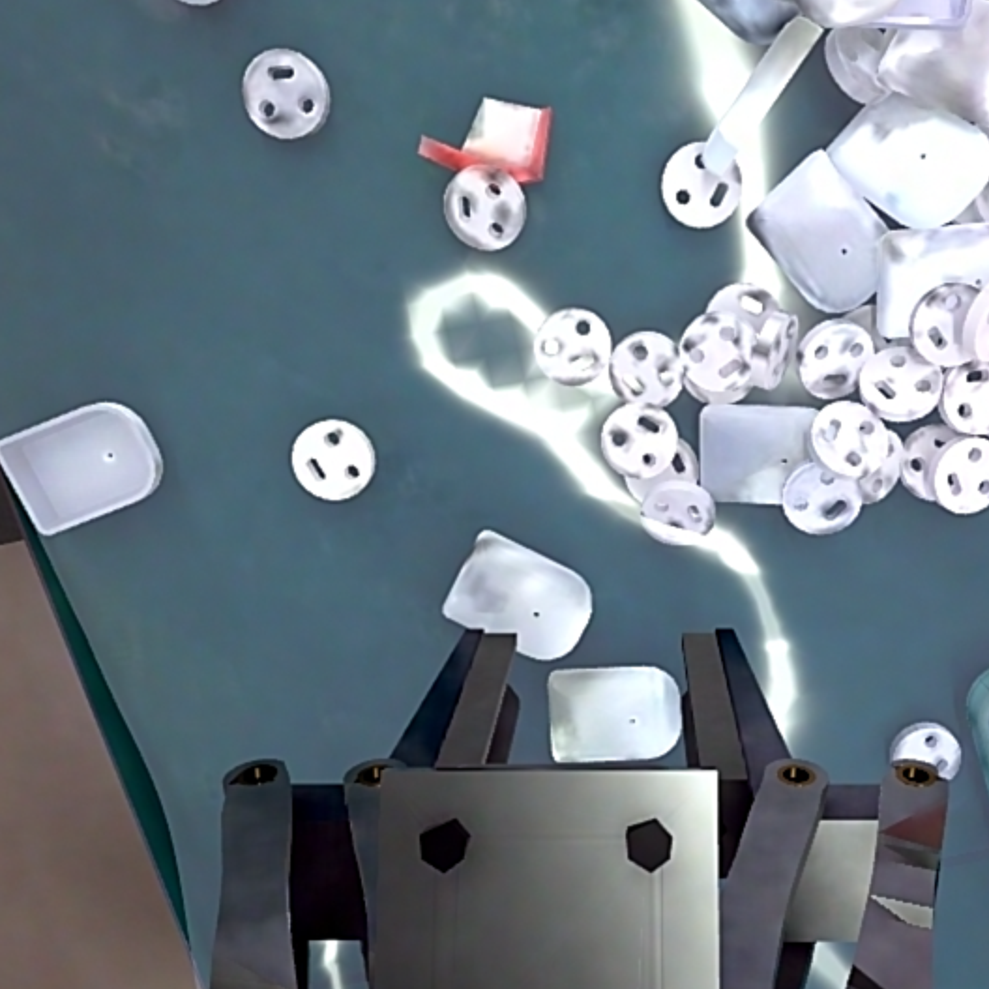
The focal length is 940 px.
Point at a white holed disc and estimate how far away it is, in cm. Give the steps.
Pixel: (255, 87)
Edges: (256, 124), (315, 65)
Span in pixels = √((315 − 256)² + (124 − 65)²) = 83 px
True span ≈ 1.8 cm
Depth = focal length × true span ÷ span in pixels = 940 × 1.8 ÷ 83 = 20.4 cm
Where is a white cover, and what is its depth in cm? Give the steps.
Pixel: (605, 712)
Edges: (613, 668), (617, 760)
Span in pixels = √((617 − 613)² + (760 − 668)²) = 92 px
True span ≈ 2.2 cm
Depth = focal length × true span ÷ span in pixels = 940 × 2.2 ÷ 92 = 22.5 cm
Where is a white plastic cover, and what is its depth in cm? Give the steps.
Pixel: (740, 461)
Edges: (759, 404), (759, 503)
Span in pixels = 503 − 404 = 99 px
True span ≈ 2.3 cm
Depth = focal length × true span ÷ span in pixels = 940 × 2.3 ÷ 99 = 21.8 cm
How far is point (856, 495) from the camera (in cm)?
21.0
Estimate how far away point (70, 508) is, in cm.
21.4
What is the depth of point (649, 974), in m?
0.074
